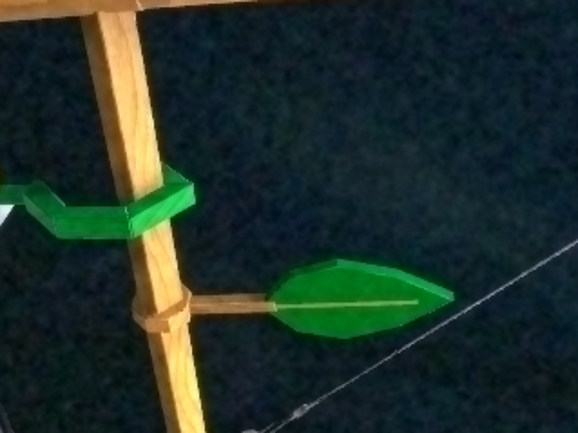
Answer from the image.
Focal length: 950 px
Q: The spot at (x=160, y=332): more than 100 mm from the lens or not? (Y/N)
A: Y
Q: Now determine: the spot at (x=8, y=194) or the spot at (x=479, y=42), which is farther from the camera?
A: The spot at (x=479, y=42) is the more distant one.
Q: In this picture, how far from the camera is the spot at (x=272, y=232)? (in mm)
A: About 528 mm.
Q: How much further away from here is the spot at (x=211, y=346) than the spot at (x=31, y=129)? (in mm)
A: Roughly 104 mm.
